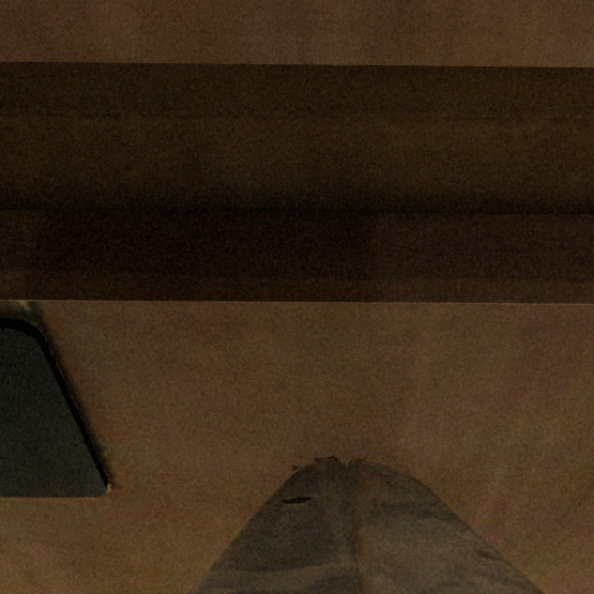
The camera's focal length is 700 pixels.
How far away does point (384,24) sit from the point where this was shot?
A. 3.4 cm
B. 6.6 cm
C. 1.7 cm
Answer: B
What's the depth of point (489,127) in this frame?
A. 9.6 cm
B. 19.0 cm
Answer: A
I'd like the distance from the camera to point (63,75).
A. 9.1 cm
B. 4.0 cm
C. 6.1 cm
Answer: A
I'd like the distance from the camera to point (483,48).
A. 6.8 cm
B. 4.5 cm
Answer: A
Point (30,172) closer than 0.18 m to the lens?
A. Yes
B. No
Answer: A
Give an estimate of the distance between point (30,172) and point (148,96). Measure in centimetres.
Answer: 2.3 cm.
